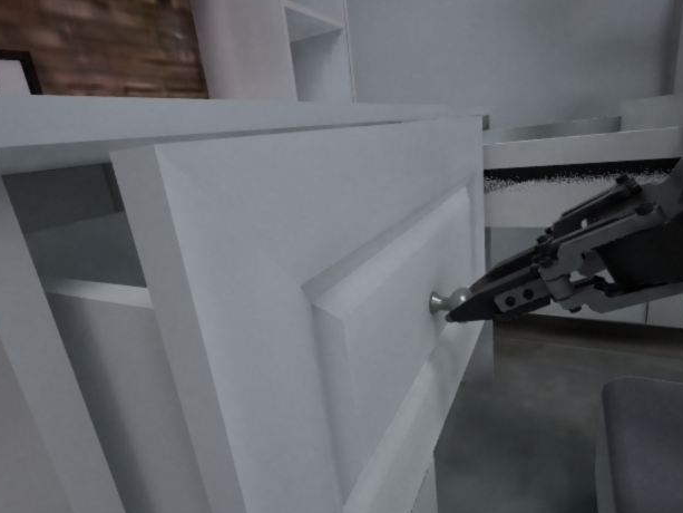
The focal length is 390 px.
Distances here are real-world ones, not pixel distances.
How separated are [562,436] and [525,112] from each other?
893mm

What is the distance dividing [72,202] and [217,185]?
28.08 inches

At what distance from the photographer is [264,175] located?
0.111m

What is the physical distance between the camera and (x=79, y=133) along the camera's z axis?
0.439 feet

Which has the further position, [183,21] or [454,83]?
[454,83]

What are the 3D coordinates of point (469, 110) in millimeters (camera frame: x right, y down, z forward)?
(215, -244, 661)

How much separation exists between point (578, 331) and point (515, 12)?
3.221 feet

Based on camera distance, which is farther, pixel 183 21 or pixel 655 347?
pixel 655 347

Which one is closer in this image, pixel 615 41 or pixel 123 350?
pixel 123 350

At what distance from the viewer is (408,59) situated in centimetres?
128.4

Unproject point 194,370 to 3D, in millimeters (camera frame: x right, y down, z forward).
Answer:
(-37, 29, 100)

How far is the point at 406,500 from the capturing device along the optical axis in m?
0.228

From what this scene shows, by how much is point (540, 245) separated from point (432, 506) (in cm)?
48.8

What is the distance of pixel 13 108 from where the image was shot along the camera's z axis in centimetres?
11.8

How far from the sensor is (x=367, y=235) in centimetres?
17.1

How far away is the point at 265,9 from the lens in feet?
2.624

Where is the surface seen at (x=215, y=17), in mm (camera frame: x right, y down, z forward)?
(-276, -524, 861)

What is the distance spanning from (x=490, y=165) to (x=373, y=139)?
295 millimetres

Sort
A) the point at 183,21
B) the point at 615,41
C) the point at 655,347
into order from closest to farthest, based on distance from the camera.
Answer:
the point at 183,21
the point at 615,41
the point at 655,347

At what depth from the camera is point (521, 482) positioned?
83.0 centimetres

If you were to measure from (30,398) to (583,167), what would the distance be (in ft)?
1.468

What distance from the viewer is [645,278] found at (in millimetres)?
168

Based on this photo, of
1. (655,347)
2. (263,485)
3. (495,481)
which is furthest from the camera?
(655,347)
